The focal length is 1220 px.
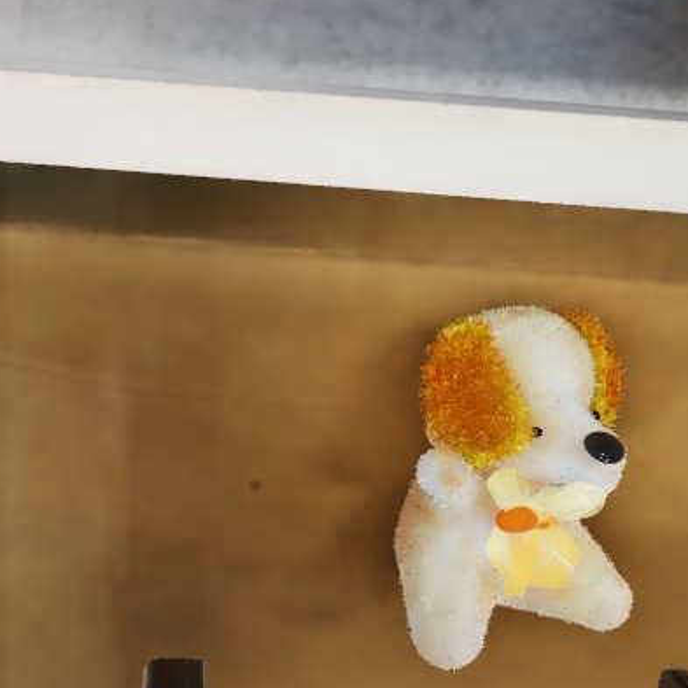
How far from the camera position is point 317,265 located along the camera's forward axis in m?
0.241

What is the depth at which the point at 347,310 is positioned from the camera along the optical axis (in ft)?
0.800

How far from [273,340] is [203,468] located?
0.031 metres

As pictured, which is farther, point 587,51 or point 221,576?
point 587,51

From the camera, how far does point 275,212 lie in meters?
0.238

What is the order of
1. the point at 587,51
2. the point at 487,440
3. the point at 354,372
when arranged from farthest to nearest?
the point at 587,51
the point at 354,372
the point at 487,440

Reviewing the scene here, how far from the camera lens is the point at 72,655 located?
0.845ft

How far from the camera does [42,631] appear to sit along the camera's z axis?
253mm

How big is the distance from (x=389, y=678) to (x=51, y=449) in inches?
3.52

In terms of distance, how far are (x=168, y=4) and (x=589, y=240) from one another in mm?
499

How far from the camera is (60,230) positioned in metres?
0.229

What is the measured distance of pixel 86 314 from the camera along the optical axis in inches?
9.29

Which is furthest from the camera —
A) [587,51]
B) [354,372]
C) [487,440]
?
[587,51]

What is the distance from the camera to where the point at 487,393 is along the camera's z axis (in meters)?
0.223

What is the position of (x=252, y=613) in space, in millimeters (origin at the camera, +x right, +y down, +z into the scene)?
(-19, 57, 259)

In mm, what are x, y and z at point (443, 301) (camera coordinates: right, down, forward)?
(20, -8, 245)

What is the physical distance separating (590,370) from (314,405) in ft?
0.178

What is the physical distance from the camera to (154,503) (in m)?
0.251

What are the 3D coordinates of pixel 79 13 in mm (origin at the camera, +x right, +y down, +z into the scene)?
(-151, -189, 684)

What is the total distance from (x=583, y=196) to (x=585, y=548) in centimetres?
9.5

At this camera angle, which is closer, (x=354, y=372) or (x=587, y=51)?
(x=354, y=372)

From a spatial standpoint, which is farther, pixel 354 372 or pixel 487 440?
pixel 354 372

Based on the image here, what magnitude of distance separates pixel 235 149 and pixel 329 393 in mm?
94
